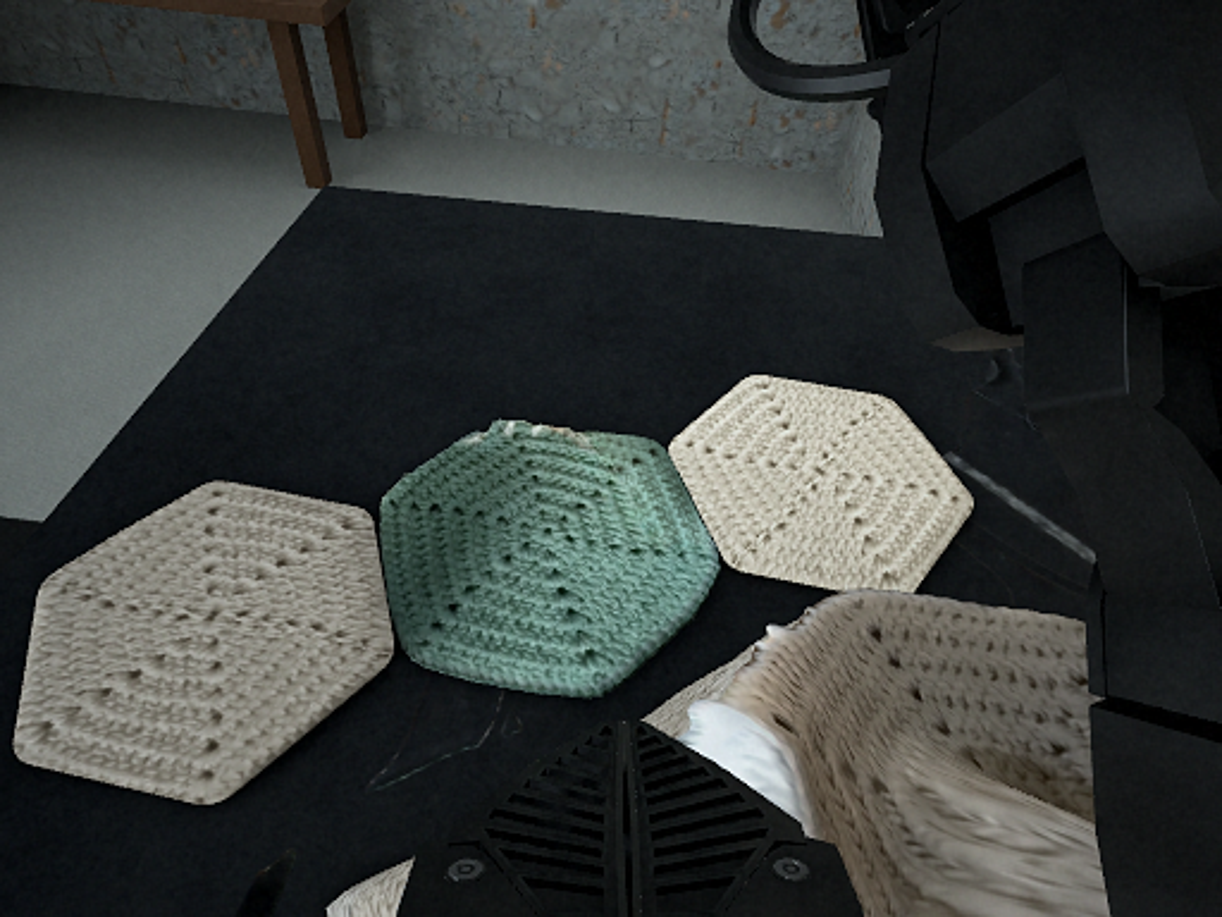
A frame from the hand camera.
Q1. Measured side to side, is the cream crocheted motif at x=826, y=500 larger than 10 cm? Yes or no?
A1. Yes.

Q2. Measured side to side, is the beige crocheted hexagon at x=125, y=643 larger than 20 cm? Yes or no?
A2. No.

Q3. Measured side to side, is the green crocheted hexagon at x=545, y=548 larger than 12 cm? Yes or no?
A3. Yes.

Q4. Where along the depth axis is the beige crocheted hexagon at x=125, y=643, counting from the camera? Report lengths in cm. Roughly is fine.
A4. 35 cm.

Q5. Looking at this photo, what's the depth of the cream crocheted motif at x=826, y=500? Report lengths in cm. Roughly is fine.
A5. 42 cm.

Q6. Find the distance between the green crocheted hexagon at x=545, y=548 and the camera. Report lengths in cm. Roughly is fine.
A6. 39 cm.

